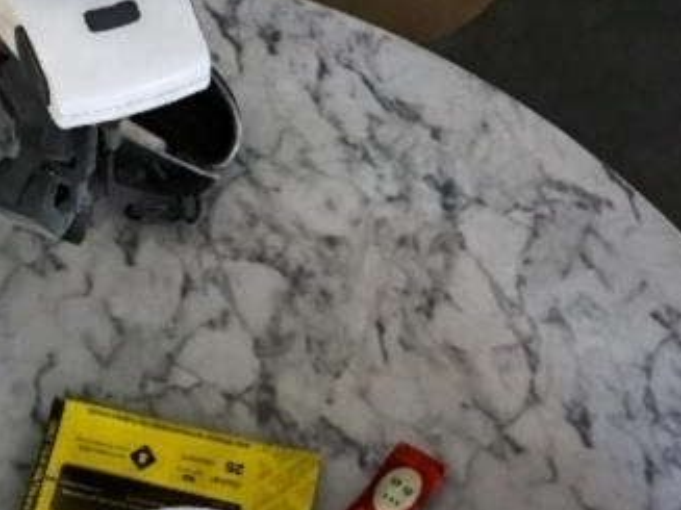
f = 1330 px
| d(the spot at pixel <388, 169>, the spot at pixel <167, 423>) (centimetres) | 27.1 |
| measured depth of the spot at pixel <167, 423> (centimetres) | 73.6 |
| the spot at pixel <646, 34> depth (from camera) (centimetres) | 147.3 |
